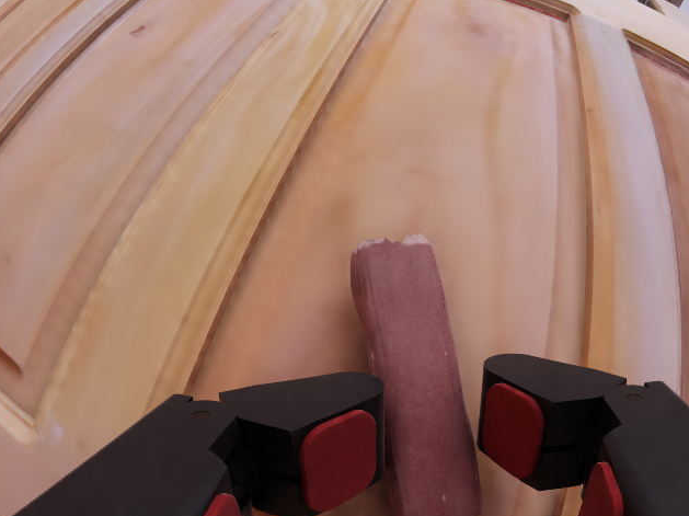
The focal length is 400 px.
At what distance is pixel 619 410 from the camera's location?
3.65 inches

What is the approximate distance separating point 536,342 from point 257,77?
0.807 feet

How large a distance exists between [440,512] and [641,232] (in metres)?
0.210

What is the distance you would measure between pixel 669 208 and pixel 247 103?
1.043 ft

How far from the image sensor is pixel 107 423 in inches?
6.29

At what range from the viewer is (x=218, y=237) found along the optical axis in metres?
0.203

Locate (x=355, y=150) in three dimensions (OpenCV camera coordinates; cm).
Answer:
(0.6, -6.7, 24.2)

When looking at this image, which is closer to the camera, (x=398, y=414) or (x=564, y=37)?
(x=398, y=414)

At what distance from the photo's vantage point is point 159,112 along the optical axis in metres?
0.254

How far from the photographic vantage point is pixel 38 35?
0.315 m

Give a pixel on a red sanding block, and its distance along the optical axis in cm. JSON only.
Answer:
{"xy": [410, 377], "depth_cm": 15.2}

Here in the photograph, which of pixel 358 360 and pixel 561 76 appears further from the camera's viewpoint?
pixel 561 76

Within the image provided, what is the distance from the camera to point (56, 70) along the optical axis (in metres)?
0.281

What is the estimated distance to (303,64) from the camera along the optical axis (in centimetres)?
26.3

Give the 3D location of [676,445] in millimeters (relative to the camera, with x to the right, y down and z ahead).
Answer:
(81, 51, 68)

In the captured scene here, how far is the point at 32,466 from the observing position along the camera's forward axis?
14.5cm

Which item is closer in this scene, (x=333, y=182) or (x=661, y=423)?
(x=661, y=423)

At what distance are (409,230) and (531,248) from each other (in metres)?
0.074
